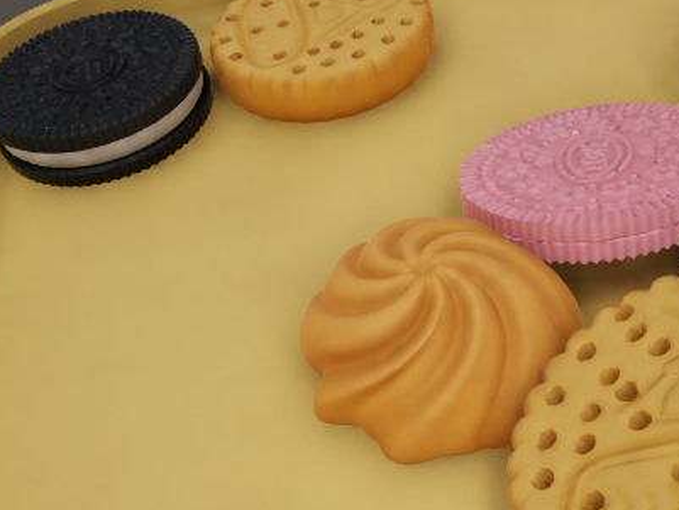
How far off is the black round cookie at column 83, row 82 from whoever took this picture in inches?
7.1
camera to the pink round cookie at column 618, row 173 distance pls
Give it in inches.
5.1
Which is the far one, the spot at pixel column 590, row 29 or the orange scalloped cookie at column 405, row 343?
spot at pixel column 590, row 29
